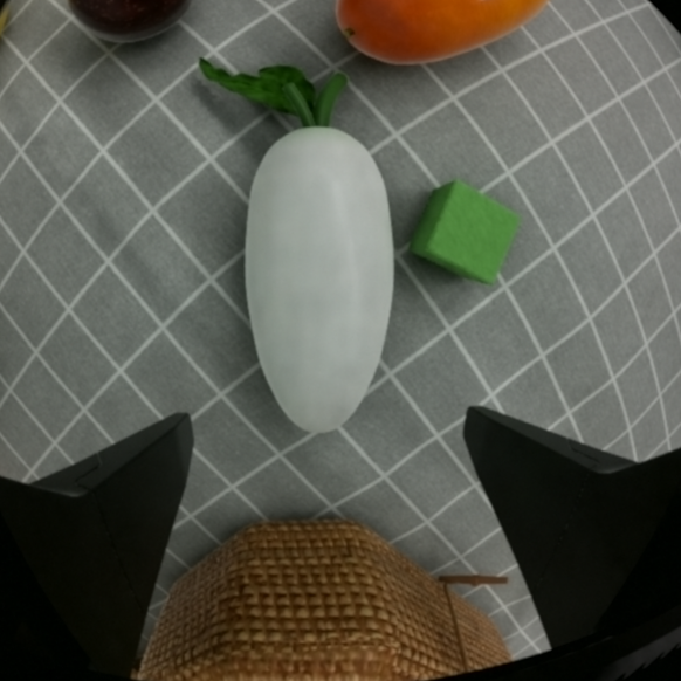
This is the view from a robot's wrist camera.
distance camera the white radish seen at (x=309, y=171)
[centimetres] 12.9 centimeters
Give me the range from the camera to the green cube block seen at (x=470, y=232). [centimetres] 15.8 centimeters
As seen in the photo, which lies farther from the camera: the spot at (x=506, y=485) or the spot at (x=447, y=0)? the spot at (x=447, y=0)
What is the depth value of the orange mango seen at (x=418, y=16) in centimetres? 11.9 centimeters
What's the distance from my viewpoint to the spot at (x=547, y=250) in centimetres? 19.6 centimeters
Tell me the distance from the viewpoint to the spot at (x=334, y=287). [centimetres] 13.5 centimeters
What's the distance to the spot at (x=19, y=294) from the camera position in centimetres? 17.8 centimeters
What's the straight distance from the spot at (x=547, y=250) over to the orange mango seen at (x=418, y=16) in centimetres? 13.5 centimeters
